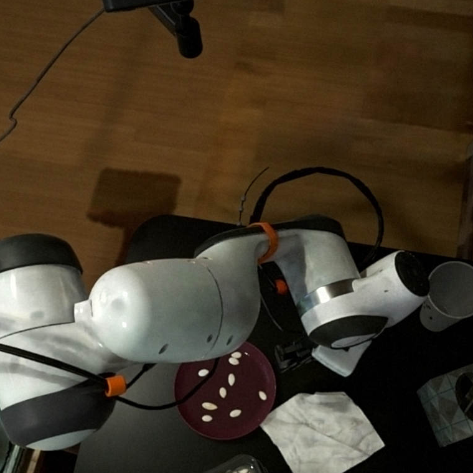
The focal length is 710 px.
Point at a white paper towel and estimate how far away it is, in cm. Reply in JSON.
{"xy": [325, 422], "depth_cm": 127.4}
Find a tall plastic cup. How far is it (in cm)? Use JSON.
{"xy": [455, 282], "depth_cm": 125.4}
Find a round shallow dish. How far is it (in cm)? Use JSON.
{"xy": [256, 378], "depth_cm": 130.6}
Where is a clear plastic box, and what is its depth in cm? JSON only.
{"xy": [224, 468], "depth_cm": 119.5}
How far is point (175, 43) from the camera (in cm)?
235.5
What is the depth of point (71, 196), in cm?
219.0
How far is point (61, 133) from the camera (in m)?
2.257
